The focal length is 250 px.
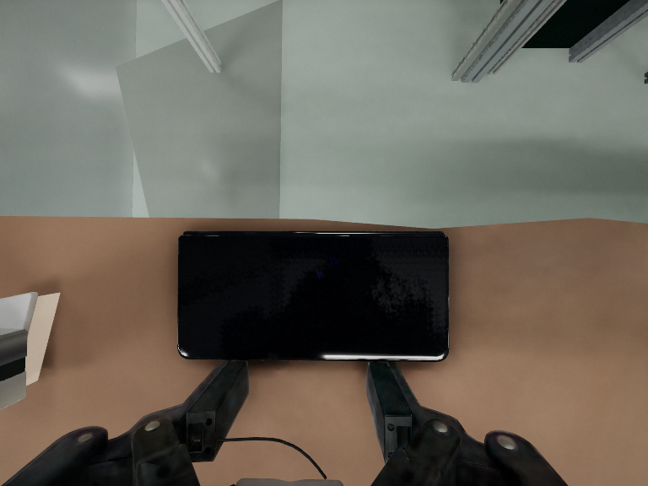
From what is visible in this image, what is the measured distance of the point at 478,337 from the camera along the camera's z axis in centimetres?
15.5

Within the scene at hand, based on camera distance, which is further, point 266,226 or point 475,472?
point 266,226

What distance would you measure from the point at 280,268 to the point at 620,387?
21.6cm

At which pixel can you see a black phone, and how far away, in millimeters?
[286, 303], 145 millimeters

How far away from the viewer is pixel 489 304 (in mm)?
155

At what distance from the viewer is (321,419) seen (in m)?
0.16

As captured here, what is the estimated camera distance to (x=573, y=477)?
15.3 cm

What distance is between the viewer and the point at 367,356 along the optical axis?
0.472ft

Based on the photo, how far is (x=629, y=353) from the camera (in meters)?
0.15

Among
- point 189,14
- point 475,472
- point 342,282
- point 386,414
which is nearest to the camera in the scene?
point 475,472

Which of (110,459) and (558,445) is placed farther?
(558,445)

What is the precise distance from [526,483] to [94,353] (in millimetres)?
219

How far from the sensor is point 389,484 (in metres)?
0.06

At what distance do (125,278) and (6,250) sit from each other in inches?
3.11

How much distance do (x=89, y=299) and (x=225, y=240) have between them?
0.10 meters

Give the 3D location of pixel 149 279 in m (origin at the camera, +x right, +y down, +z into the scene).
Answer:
(-0.110, 0.023, 0.159)

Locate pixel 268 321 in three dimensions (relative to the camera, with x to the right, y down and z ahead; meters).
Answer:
(-0.032, 0.045, 0.145)

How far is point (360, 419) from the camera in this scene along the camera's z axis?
0.16 m
